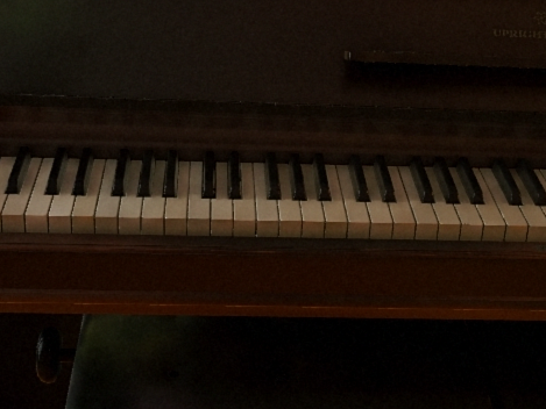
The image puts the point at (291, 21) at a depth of 4.2 feet.
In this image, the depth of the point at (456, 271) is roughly 3.8 feet.
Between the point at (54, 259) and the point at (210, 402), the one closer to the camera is the point at (54, 259).
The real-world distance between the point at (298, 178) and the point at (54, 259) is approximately 0.9 feet.
